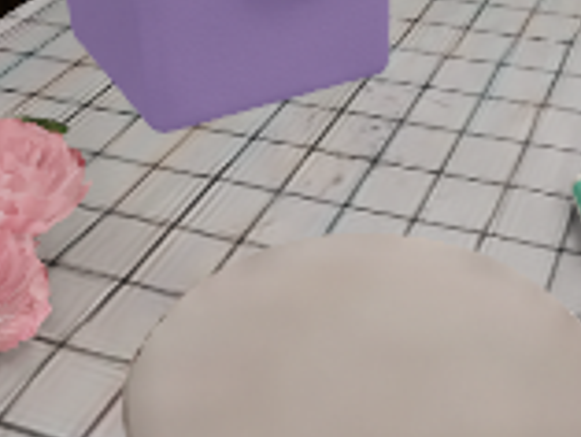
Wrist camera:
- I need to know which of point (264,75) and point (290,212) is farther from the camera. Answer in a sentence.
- For point (264,75) versus point (290,212), the deeper object is point (290,212).
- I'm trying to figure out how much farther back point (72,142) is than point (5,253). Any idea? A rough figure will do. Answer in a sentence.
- Depth-wise, point (72,142) exceeds point (5,253) by 0.19 m.
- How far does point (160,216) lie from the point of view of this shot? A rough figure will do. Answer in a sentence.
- The distance between the lens and point (160,216) is 0.54 m.
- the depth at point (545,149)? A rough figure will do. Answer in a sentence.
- The camera is separated from point (545,149) by 0.57 m.
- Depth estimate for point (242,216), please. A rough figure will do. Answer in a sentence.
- The image puts point (242,216) at a depth of 0.53 m.
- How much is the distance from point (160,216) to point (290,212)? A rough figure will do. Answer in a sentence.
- The 3D distance between point (160,216) and point (290,212) comes to 0.07 m.
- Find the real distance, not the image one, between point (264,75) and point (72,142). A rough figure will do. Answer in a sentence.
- The real-world distance between point (264,75) and point (72,142) is approximately 0.37 m.
